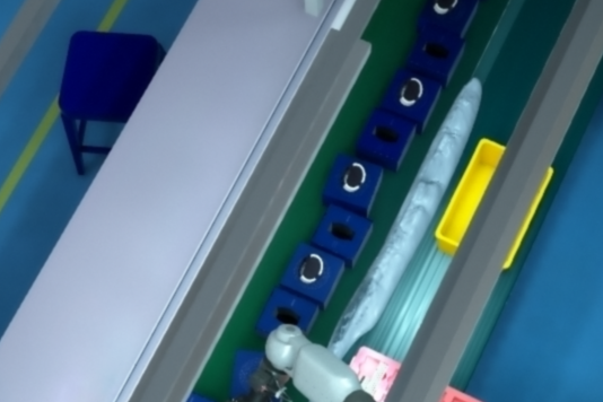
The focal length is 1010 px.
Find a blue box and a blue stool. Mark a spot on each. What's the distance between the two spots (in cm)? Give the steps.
Blue box: pixel (381, 149), depth ≈ 264.5 cm
Blue stool: pixel (93, 79), depth ≈ 326.9 cm
Offset in the image plane ≈ 90.7 cm
Depth offset = 326.9 - 264.5 = 62.4 cm
Straight-line distance = sqrt(offset in the image plane^2 + depth offset^2) = sqrt(90.7^2 + 62.4^2) = 110.1 cm
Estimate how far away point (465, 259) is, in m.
1.42
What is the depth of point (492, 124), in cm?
272.4
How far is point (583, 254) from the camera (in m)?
3.41
